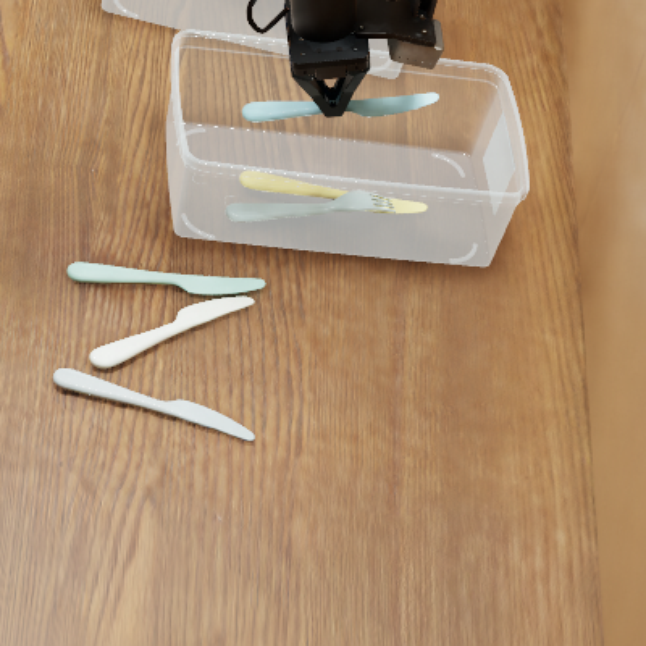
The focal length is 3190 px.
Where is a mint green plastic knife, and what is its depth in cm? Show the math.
Pixel: (123, 276)
Endpoints: (67, 271), (258, 289)
Span in the image = √((258 - 67)² + (289 - 271)²) = 192 px
Physical span ≈ 16.6 cm
Depth = focal length · physical span / span in the image = 3190 · 16.6 / 192 = 275.8 cm
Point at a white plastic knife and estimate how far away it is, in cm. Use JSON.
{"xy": [189, 320], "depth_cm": 271.5}
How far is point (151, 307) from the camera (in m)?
2.73
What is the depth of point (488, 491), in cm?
266.7
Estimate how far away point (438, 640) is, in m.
2.53
